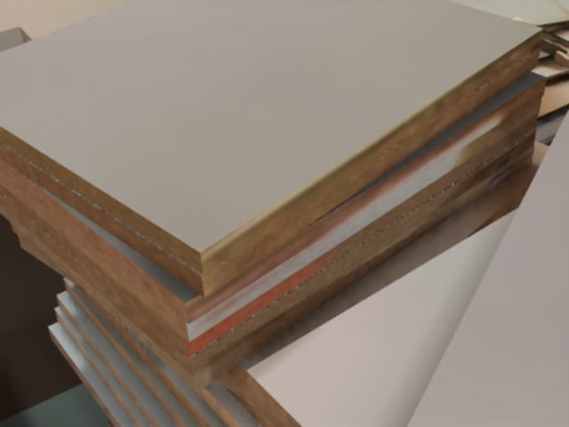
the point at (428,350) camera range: 347 mm
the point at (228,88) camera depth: 453 mm
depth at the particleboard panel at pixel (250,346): 409 mm
